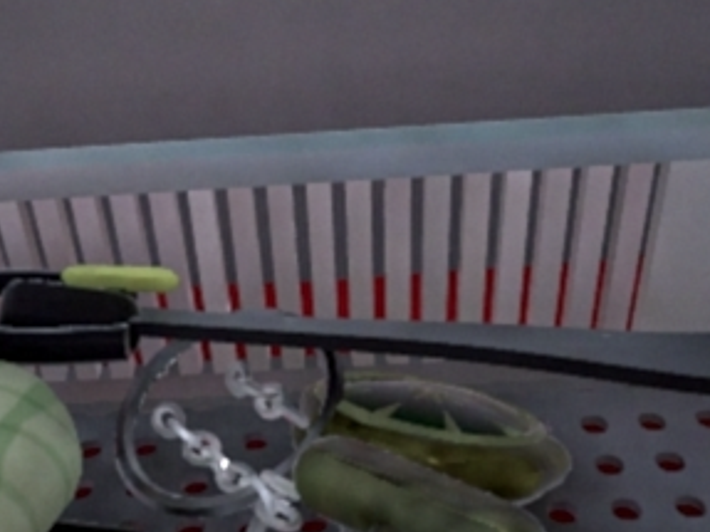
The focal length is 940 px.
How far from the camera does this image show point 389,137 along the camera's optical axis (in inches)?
5.62

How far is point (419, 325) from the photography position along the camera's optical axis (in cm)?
13.5

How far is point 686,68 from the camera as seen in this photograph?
0.194 metres

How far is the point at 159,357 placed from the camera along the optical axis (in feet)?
0.482

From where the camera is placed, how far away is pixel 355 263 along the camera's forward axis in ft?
0.494

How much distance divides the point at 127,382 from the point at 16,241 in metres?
0.032

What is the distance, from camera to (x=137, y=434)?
155 mm

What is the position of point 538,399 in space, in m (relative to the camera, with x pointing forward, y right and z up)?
(0.160, 0.030, -0.023)

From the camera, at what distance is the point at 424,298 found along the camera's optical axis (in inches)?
6.10

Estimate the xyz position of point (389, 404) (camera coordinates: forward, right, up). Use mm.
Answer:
(133, 5, -20)

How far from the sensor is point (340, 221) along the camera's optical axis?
0.207 metres

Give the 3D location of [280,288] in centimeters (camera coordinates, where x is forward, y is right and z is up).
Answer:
(15.2, -1.2, -0.4)

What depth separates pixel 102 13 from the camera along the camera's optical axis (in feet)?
0.592
